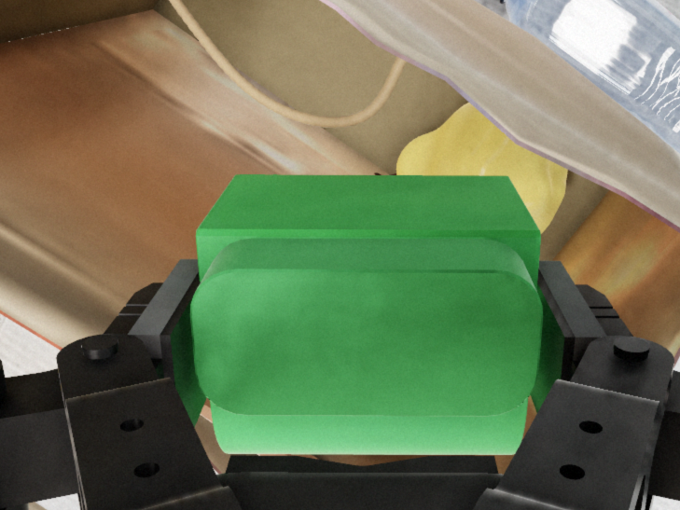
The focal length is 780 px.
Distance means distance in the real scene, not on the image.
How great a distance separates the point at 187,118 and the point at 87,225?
0.126 meters

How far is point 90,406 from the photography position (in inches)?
3.55

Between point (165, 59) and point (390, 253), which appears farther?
point (165, 59)

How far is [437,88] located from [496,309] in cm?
34.5

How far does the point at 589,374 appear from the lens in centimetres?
10.4

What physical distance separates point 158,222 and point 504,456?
0.153 metres

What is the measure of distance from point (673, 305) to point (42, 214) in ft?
0.668

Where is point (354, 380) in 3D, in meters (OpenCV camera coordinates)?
(0.003, 0.021, 0.129)

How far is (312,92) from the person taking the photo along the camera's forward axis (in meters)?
0.471

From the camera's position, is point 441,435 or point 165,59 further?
point 165,59

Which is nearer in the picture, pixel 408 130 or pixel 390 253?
pixel 390 253

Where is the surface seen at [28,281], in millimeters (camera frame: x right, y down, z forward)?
(-93, 8, 240)

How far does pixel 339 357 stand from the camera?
0.128 m

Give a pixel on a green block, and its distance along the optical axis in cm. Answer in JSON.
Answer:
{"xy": [282, 312], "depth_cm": 12.6}

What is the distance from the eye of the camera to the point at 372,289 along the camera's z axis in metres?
0.123

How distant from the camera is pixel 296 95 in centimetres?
47.4

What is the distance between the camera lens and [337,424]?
5.94 inches

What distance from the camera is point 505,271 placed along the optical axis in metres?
0.121
